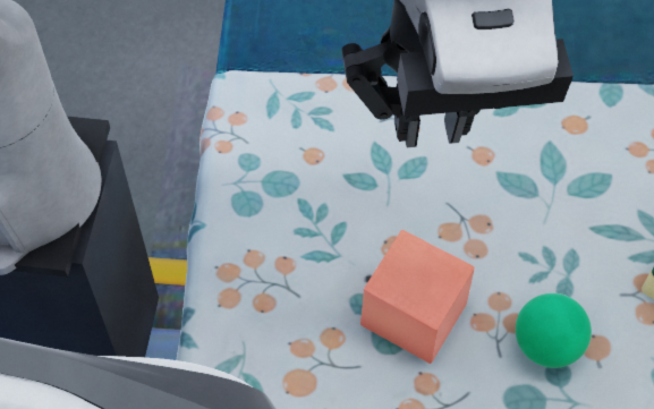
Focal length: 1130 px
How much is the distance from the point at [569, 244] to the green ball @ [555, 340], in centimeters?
13.8
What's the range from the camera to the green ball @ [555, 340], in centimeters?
93.2
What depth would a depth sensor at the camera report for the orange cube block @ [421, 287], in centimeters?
94.3
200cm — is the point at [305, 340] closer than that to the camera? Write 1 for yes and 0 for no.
1
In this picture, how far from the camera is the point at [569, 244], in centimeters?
104.3
